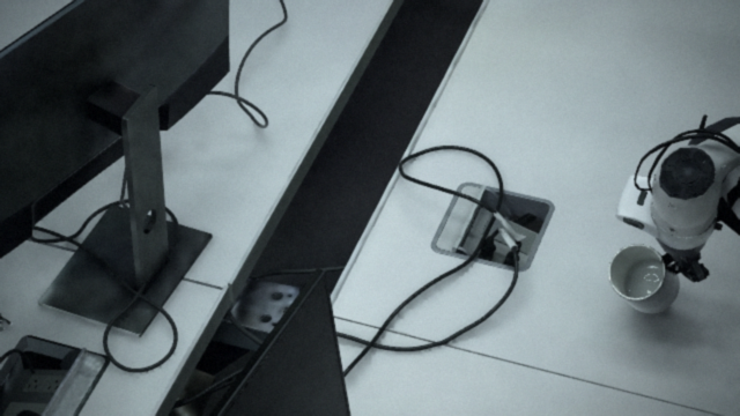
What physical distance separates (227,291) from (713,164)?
0.819 m

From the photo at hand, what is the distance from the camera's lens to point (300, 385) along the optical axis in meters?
2.399

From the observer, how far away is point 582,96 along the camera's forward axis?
3299mm

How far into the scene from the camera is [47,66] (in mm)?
2691

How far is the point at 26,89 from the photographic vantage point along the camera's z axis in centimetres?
267.6

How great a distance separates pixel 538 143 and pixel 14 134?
0.912 m

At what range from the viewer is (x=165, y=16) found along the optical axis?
2854mm

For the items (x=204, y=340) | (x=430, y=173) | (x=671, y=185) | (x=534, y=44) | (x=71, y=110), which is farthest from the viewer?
(x=534, y=44)

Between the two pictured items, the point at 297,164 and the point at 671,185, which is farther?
the point at 297,164

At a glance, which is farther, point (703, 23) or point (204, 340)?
point (703, 23)

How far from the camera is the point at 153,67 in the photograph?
289.0 cm

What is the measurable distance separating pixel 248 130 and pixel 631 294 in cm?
72.0

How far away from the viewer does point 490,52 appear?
3.387 metres

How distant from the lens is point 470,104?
3295 millimetres

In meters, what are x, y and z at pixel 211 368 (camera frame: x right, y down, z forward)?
(-0.251, 0.252, 3.160)

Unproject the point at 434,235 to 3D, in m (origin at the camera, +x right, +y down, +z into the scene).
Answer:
(0.099, 0.042, 3.083)

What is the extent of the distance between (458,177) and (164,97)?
0.503 metres

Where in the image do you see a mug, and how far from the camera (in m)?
(629, 276), 2.932 m
